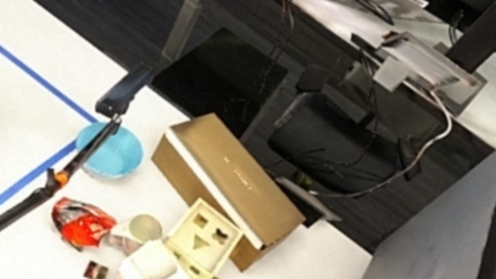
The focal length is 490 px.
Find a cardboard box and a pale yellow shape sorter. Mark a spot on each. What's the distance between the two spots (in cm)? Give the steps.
Cardboard box: at (246, 191), depth ≈ 131.3 cm
Pale yellow shape sorter: at (189, 229), depth ≈ 116.6 cm
Gap in the image plane ≈ 15.2 cm
Depth gap = 131.3 − 116.6 = 14.7 cm
Total distance = √(gap in the image plane² + depth gap²) = √(15.2² + 14.7²) = 21.1 cm
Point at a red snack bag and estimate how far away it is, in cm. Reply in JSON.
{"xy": [88, 226], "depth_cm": 111.4}
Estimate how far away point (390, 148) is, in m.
2.379
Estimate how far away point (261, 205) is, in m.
1.306
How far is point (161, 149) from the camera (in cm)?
137.1
